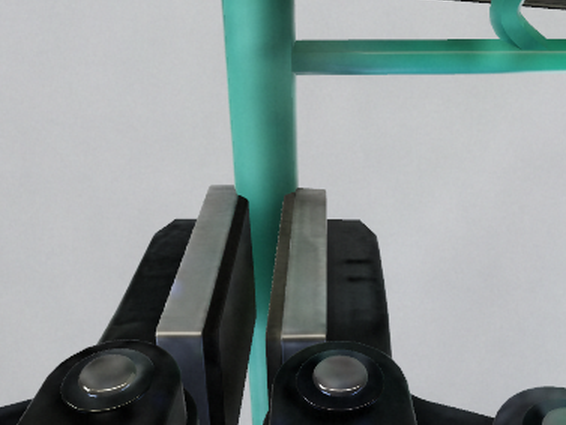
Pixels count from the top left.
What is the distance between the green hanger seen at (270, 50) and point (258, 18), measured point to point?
About 4 millimeters.
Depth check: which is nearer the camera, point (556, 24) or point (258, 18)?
Point (258, 18).
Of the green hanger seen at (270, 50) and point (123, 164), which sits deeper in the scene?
Point (123, 164).
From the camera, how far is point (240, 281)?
About 82 millimeters.
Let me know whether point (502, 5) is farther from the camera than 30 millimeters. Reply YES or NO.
YES.
